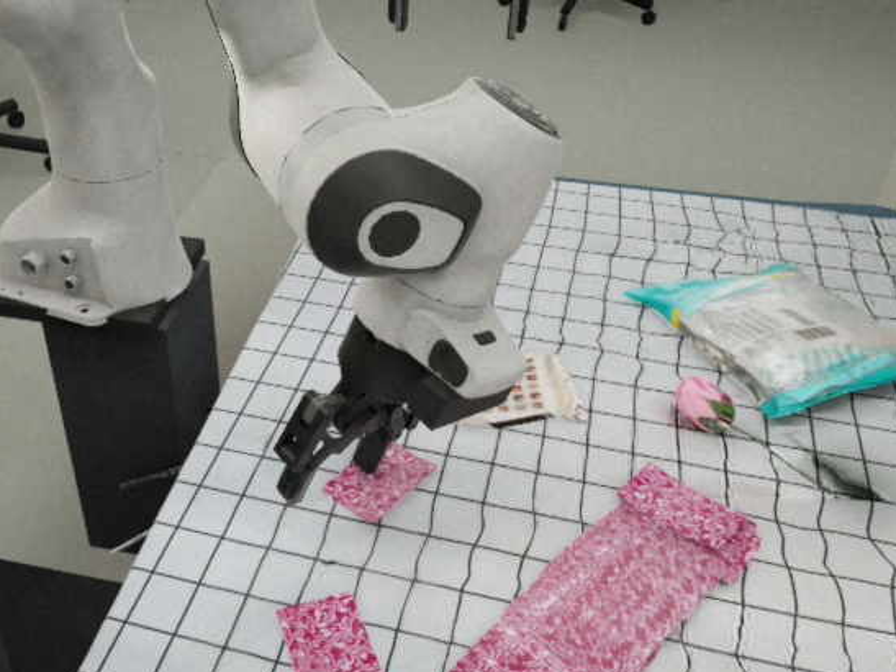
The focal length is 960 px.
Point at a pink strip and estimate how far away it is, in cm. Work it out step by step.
Location: (580, 661)
Opposite edges: (540, 571), (643, 668)
Size in pixels = sqrt((643 - 540)**2 + (668 - 571)**2) = 141 px
Physical size ~ 9.9 cm
Distance from the camera = focal length * physical size / size in pixels = 960 * 9.9 / 141 = 67.4 cm
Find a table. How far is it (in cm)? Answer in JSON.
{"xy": [873, 208], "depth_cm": 119.1}
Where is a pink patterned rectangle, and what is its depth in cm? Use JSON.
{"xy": [398, 467], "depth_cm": 82.0}
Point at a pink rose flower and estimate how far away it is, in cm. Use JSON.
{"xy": [708, 418], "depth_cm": 84.1}
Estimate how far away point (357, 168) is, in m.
0.547
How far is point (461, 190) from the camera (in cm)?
57.6
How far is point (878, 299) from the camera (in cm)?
102.9
